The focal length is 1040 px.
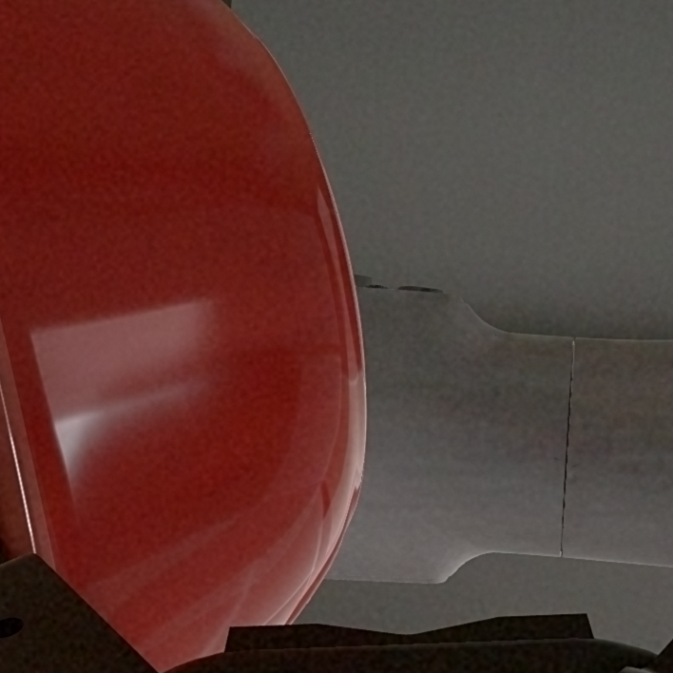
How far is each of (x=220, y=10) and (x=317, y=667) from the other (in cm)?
10.1

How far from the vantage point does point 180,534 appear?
12.2cm

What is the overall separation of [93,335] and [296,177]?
0.04 metres

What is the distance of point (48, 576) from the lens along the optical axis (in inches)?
3.43

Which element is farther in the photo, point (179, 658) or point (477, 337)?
point (477, 337)

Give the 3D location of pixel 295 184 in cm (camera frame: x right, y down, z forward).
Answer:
(-0.5, -2.0, 14.0)

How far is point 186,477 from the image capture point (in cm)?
12.1

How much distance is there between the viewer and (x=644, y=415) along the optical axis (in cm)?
45.9

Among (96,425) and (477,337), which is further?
(477,337)

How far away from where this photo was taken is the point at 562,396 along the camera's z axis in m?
0.47

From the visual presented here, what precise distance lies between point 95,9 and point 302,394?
54 mm

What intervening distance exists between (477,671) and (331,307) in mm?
68

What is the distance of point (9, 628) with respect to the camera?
0.270 feet

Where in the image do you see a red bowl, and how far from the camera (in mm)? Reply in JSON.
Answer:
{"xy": [105, 96], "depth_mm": 121}

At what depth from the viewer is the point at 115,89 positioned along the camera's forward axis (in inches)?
4.82

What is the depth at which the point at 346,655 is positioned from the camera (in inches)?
3.31

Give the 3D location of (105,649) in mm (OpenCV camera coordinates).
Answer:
(-17, 23, 77)
